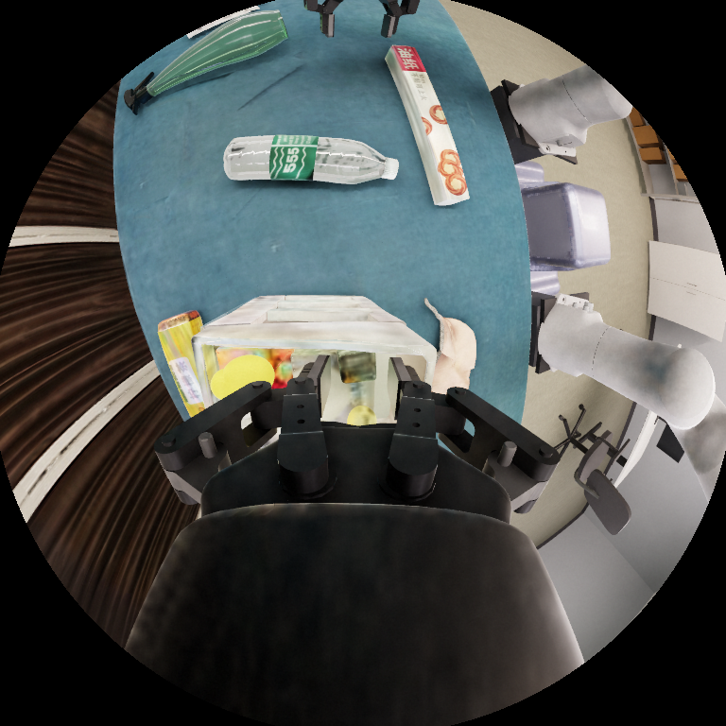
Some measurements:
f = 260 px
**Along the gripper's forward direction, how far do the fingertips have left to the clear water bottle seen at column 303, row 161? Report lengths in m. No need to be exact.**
0.16 m

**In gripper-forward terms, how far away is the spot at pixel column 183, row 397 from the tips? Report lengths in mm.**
124 mm

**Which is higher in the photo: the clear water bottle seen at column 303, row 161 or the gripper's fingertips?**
The clear water bottle seen at column 303, row 161

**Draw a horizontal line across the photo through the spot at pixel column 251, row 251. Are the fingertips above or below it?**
Below

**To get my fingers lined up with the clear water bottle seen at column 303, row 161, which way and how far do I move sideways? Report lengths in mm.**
Left 66 mm

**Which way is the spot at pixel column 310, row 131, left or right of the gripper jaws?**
Left

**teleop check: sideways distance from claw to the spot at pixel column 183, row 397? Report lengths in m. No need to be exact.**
Left 0.25 m

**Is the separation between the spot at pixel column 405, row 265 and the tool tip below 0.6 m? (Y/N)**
Y

